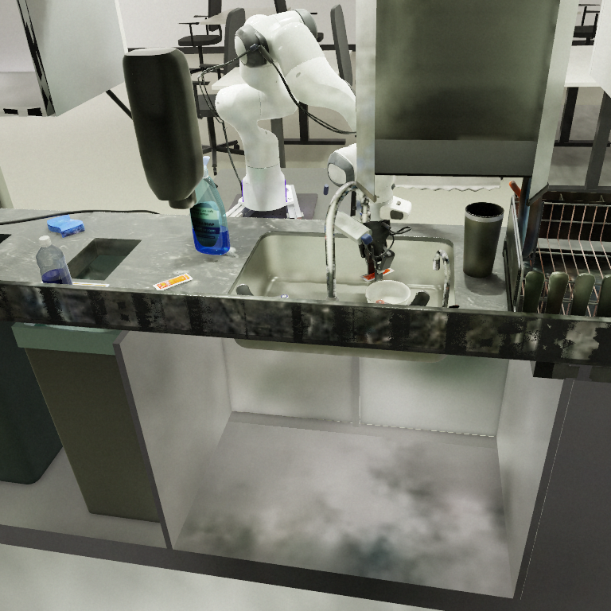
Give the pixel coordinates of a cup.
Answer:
(485, 223)

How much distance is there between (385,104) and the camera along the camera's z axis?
1.152 metres

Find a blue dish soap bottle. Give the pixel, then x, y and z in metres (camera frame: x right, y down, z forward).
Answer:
(207, 223), at (-0.254, -0.211, 1.566)

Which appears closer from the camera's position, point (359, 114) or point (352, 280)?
point (359, 114)

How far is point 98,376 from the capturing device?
1522 mm

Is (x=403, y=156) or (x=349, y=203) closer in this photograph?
(x=403, y=156)

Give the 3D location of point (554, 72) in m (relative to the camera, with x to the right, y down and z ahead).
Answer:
(0.378, -0.353, 0.918)

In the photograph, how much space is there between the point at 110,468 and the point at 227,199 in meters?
1.046

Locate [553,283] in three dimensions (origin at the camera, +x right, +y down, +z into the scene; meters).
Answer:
(0.460, -0.041, 1.123)

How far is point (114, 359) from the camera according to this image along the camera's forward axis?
4.848 feet

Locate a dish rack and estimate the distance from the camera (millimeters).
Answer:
(583,293), 1122 millimeters

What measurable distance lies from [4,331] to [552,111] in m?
1.536

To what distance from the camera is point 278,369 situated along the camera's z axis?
81.78 inches

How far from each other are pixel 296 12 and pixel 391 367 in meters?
1.091

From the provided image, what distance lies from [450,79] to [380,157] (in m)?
0.195

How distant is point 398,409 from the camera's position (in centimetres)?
207.0

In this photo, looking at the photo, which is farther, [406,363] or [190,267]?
[406,363]

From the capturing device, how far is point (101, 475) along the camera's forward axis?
174.4 cm

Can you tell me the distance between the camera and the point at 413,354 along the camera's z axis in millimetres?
1382

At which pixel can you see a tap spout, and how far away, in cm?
(328,243), 119.2 cm

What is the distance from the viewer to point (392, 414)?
6.852 ft
